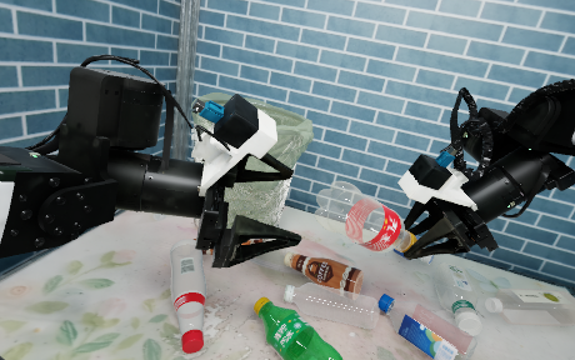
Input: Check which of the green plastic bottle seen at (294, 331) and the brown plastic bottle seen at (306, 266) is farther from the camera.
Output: Looks like the brown plastic bottle.
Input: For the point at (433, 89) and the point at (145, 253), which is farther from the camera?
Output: The point at (433, 89) lies farther out.
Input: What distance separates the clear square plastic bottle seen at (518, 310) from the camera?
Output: It's 63.2 centimeters away.
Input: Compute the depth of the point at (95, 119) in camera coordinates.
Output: I'd say 24.7 centimeters.
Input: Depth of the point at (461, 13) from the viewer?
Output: About 71.3 centimeters from the camera.
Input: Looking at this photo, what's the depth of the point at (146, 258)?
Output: The point at (146, 258) sits about 63.1 centimeters away.
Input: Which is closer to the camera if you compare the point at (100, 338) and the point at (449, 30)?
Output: The point at (100, 338) sits closer.
